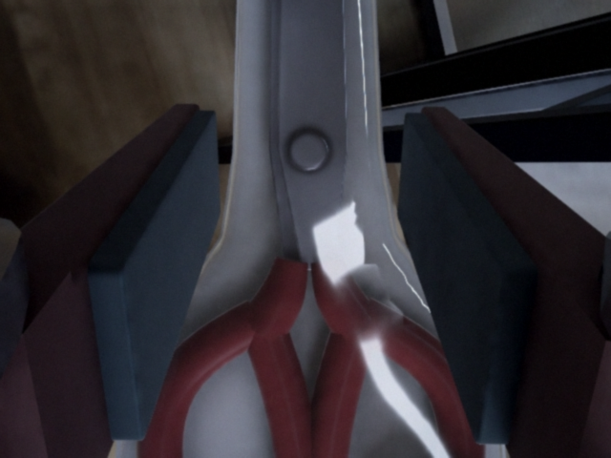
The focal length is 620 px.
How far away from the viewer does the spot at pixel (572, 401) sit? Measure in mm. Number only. 46
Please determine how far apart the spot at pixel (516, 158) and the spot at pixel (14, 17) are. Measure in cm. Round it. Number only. 54
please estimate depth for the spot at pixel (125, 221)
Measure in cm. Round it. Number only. 6
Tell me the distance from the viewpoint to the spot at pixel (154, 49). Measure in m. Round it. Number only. 0.69
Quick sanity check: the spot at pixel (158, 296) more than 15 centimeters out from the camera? Nope
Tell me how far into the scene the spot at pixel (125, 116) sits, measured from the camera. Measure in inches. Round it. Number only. 27
